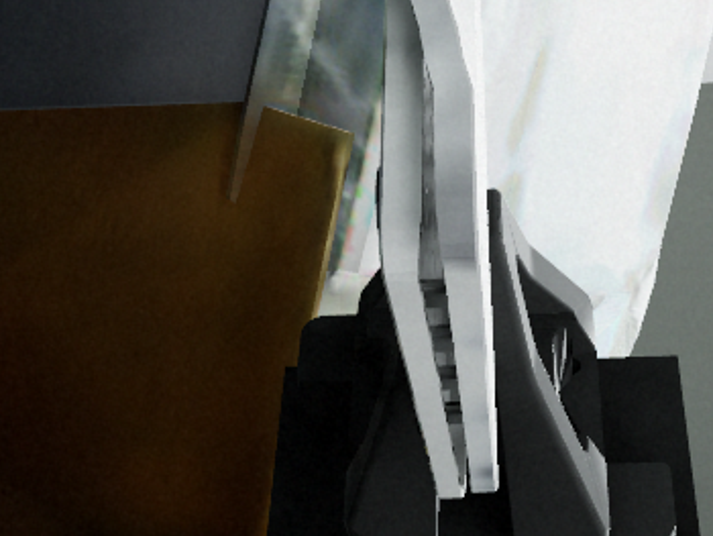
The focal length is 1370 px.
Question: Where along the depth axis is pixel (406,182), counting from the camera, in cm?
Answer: 17 cm.

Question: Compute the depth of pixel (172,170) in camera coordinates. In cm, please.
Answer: 53 cm.

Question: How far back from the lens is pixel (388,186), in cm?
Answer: 17 cm.

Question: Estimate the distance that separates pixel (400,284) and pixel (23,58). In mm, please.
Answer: 221 mm.

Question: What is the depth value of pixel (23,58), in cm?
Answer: 37 cm.

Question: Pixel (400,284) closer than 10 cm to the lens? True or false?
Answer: False.

